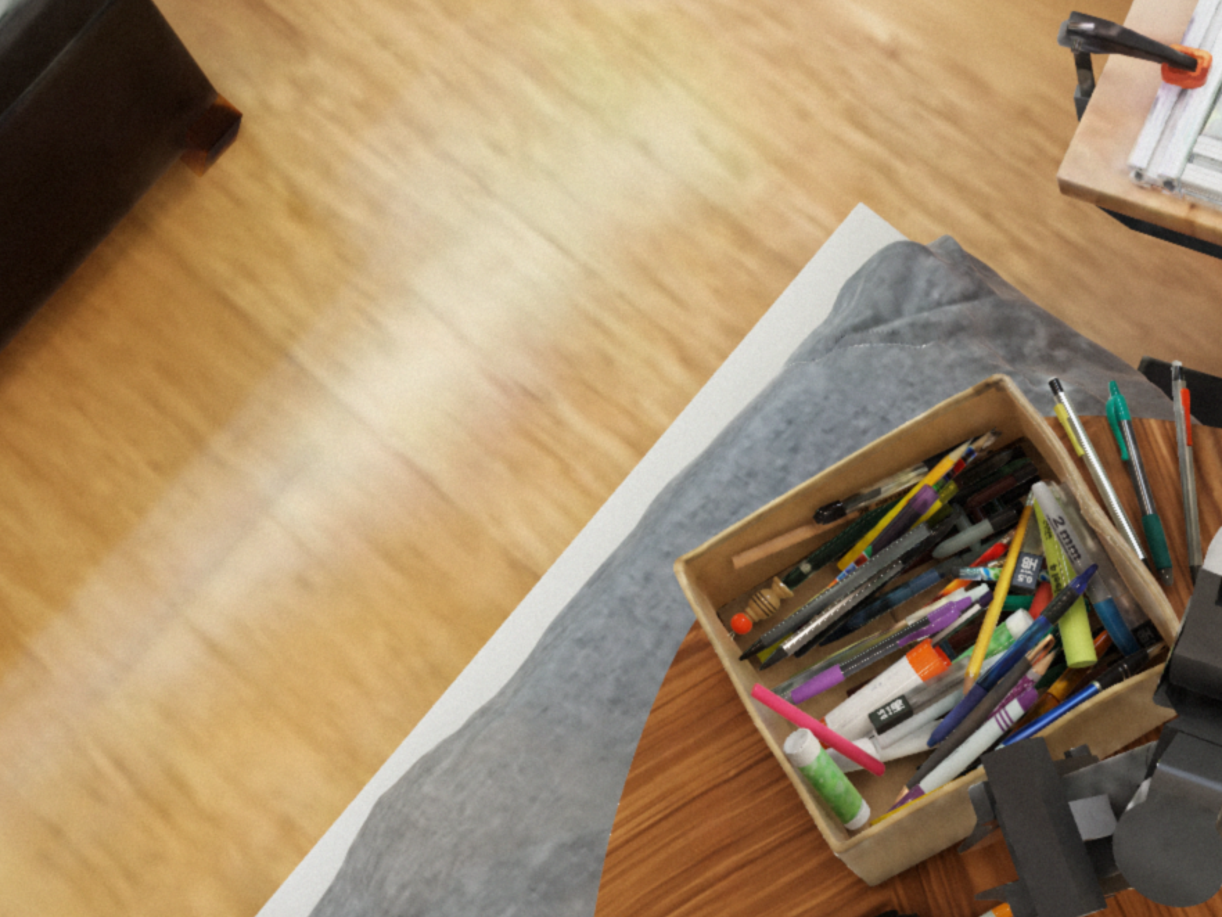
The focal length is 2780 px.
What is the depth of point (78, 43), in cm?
278.1
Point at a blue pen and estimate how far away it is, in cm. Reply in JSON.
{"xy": [1007, 664], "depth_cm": 161.7}
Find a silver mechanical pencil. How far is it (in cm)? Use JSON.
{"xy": [1122, 522], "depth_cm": 168.2}
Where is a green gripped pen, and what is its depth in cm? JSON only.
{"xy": [1156, 546], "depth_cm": 166.9}
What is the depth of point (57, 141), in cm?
286.4
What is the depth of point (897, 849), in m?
1.606
